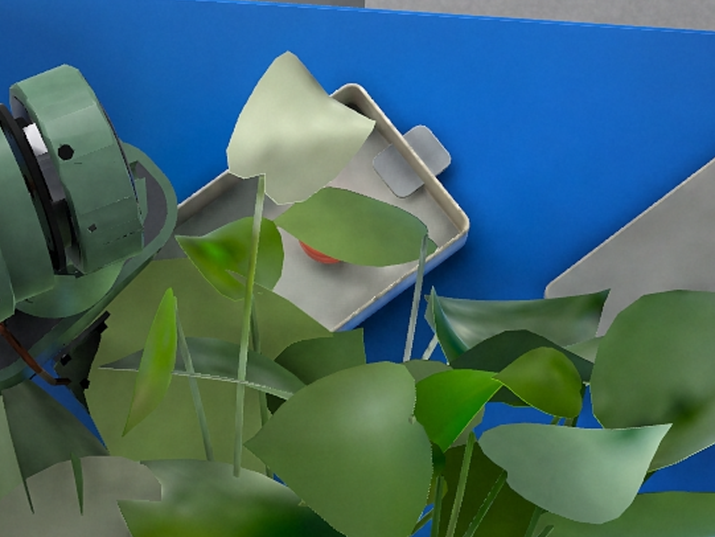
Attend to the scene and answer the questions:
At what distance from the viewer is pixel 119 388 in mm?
748

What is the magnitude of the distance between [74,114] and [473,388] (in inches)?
7.78

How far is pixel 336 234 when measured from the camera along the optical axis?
2.669 feet

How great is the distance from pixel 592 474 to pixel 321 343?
114mm

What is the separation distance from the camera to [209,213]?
0.932 meters

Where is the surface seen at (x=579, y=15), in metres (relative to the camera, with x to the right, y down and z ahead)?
(0.154, -0.176, 1.403)

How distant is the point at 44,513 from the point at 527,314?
22.3 centimetres

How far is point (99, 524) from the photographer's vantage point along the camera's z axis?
0.673 m

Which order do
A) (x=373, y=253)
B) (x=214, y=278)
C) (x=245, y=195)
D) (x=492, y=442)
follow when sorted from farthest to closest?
1. (x=245, y=195)
2. (x=373, y=253)
3. (x=214, y=278)
4. (x=492, y=442)

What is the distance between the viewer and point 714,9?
4.611 feet

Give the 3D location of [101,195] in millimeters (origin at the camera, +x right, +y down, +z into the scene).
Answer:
(-67, -19, 527)

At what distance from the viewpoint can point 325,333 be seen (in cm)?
71.0

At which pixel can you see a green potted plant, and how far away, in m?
[194, 421], 0.730 m

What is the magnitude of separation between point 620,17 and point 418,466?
0.819m

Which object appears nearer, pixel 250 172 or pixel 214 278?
pixel 250 172

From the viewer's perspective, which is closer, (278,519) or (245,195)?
(278,519)

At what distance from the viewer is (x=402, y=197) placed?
36.77 inches

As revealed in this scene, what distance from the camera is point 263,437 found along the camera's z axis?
2.115 feet
